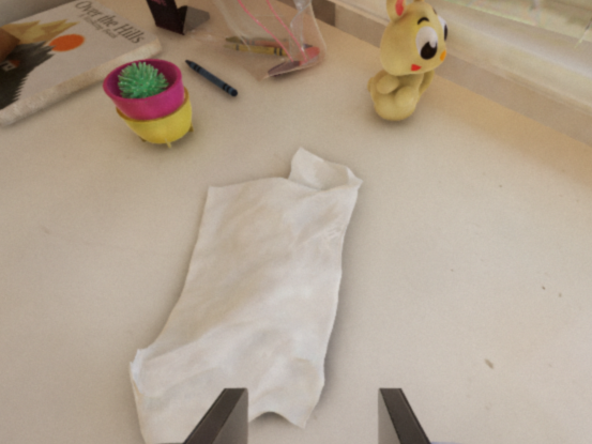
Distance of the yellow bunny toy at (415, 57) from the lens?
=> 10.0 inches
From the white paper towel at (243, 249), how far is the yellow bunny toy at (415, 57)?
=> 7.7 inches
Which is closer: the white paper towel at (243, 249), the clear plastic bag at (222, 12)?
=> The white paper towel
Quick one: depth of the book at (86, 34)?
=> 16.1 inches
